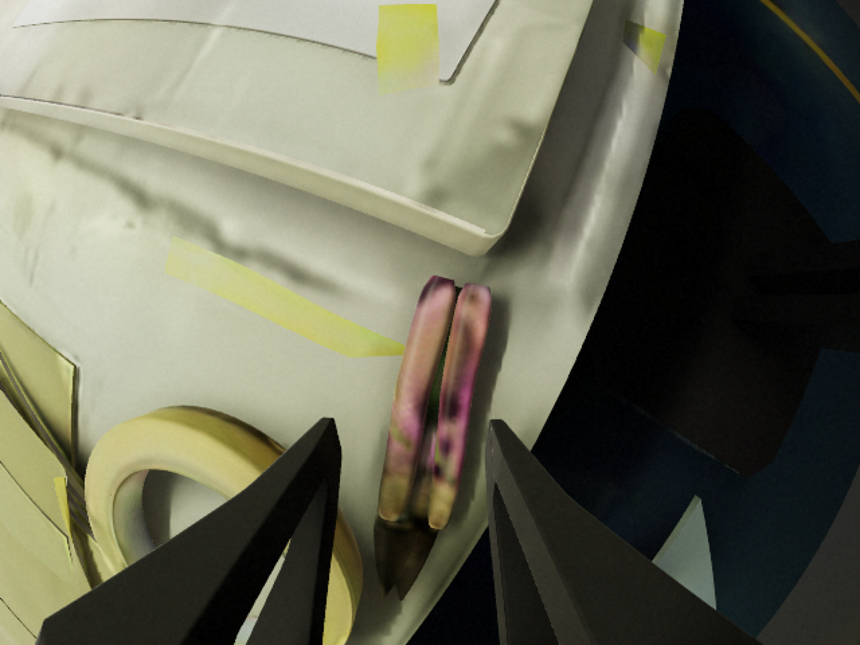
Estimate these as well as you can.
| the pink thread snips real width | 2.1 cm |
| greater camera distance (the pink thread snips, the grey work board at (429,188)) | The pink thread snips |
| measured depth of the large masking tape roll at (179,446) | 8.7 cm |
